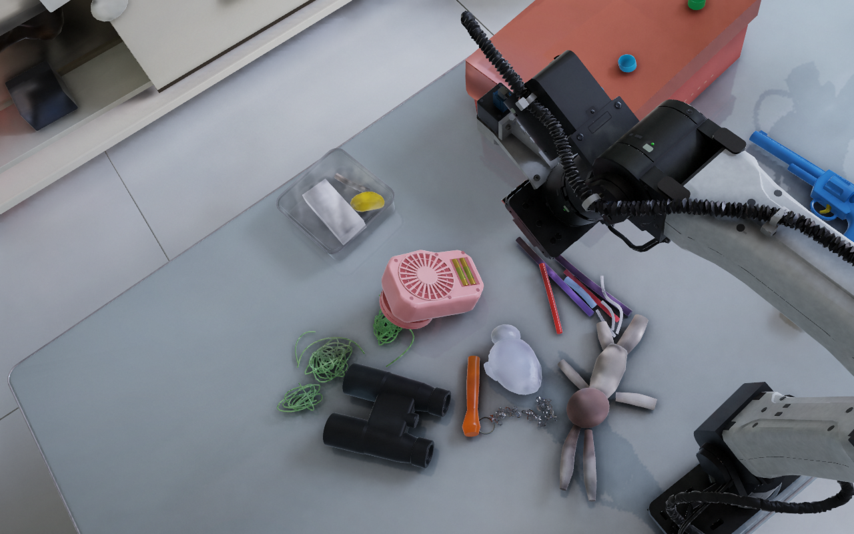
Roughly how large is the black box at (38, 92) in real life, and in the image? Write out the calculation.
Physical size ~ 12.4 cm
Edge pixels: (27, 70), (54, 121)
Apparent size = sqrt((54 - 27)**2 + (121 - 70)**2) = 58 px
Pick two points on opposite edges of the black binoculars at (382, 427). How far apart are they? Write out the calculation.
Physical size ~ 9.5 cm
Edge pixels: (374, 456), (399, 375)
Apparent size = sqrt((399 - 374)**2 + (456 - 375)**2) = 85 px
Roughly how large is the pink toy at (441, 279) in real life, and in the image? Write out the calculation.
Physical size ~ 12.2 cm
Edge pixels: (379, 301), (476, 268)
Apparent size = sqrt((476 - 379)**2 + (301 - 268)**2) = 102 px
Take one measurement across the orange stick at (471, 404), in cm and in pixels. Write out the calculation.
Physical size ~ 9.4 cm
Edge pixels: (471, 355), (471, 436)
Apparent size = 436 - 355 = 81 px
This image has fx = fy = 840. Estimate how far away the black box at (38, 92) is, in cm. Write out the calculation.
Distance from the camera = focal length * physical size / apparent size = 840 * 12.4 / 58 = 179.6 cm
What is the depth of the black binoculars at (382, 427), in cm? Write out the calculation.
Distance from the camera = focal length * physical size / apparent size = 840 * 9.5 / 85 = 93.9 cm
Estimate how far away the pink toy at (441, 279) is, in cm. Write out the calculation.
Distance from the camera = focal length * physical size / apparent size = 840 * 12.2 / 102 = 100.5 cm
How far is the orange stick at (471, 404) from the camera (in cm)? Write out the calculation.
Distance from the camera = focal length * physical size / apparent size = 840 * 9.4 / 81 = 97.5 cm
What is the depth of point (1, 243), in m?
1.711
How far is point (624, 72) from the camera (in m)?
0.999
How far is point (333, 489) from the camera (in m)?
0.947
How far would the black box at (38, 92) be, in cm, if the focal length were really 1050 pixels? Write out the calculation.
Distance from the camera = focal length * physical size / apparent size = 1050 * 12.4 / 58 = 224.5 cm
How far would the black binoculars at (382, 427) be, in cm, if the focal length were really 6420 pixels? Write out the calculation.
Distance from the camera = focal length * physical size / apparent size = 6420 * 9.5 / 85 = 717.5 cm
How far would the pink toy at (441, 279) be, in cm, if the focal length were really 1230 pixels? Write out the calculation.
Distance from the camera = focal length * physical size / apparent size = 1230 * 12.2 / 102 = 147.1 cm
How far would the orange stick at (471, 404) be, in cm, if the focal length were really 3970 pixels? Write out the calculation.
Distance from the camera = focal length * physical size / apparent size = 3970 * 9.4 / 81 = 460.7 cm
